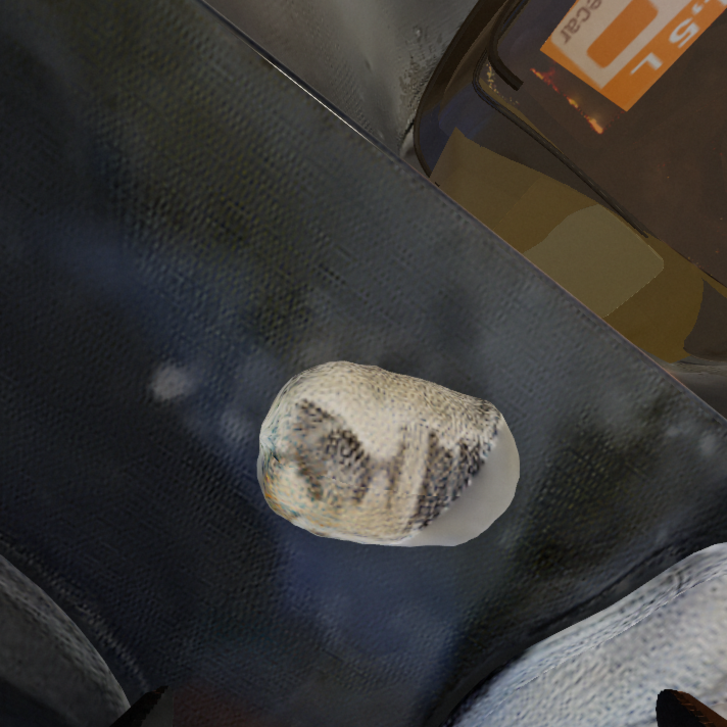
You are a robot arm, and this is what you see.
Q: Identify whichever of the spot at 349,105 and the spot at 442,390 lies farther from the camera. Return JSON.
A: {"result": "spot at 349,105"}
Q: Identify whichever of the spot at 607,694 and the spot at 454,409 lies farther from the camera. Return JSON.
A: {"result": "spot at 607,694"}
Q: Are the camera and the spot at 475,716 separated by more than 9 centimeters? Return JSON.
A: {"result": true}
Q: I want to know how far the spot at 637,661 is from the camera. Measure in centimeters. Return JSON.
A: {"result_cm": 13.7}
Q: Quick one: depth of the spot at 549,723? Measure in centimeters. Return JSON.
A: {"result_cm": 14.6}
Q: How far is it from the spot at 475,716 over to the spot at 637,661? Measure in centimeters. Return JSON.
A: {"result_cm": 4.5}
Q: Please determine how far apart the spot at 549,723 and the spot at 349,105 are. Measure in centimeters. Return JSON.
A: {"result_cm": 25.7}
